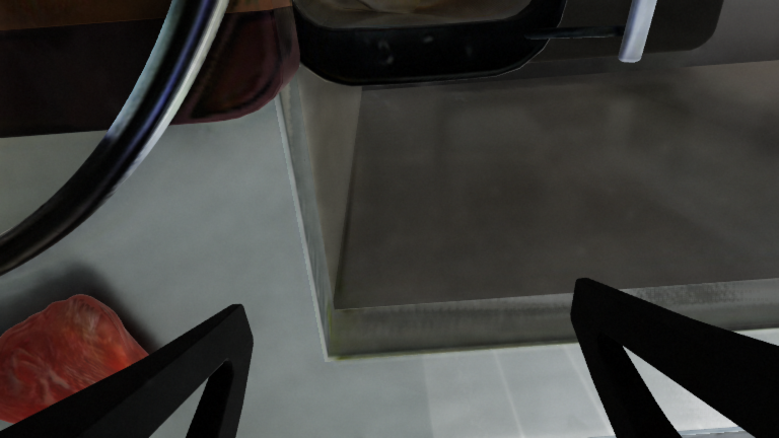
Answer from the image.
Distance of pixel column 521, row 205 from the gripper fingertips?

275 millimeters

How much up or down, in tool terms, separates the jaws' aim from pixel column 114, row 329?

Down 35 millimeters

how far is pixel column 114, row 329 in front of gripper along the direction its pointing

32 millimeters

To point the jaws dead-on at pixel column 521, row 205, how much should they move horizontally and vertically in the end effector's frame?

Right 115 millimeters, then down 85 millimeters

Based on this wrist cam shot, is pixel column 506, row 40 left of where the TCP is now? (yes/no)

No

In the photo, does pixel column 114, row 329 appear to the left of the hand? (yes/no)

Yes

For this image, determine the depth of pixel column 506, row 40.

221 millimeters

